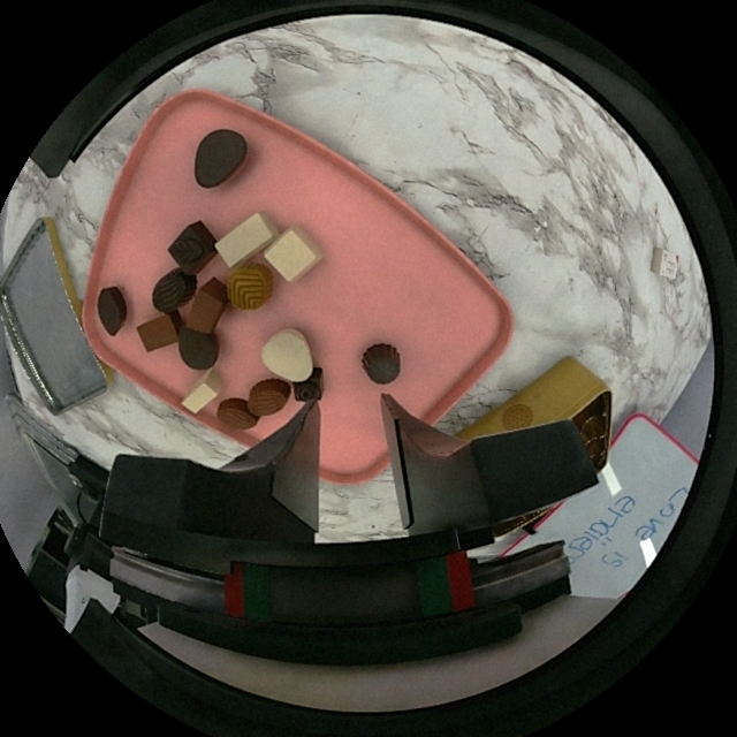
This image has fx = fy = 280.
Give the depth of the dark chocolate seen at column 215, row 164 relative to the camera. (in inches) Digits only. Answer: 4.3
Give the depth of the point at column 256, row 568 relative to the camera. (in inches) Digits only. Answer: 1.0
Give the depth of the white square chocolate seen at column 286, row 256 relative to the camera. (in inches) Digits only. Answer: 5.6
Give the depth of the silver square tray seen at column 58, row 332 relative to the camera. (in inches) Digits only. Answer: 5.9
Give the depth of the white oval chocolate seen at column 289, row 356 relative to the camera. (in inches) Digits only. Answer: 6.9
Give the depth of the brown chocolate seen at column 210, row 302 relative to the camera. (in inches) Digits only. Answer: 5.5
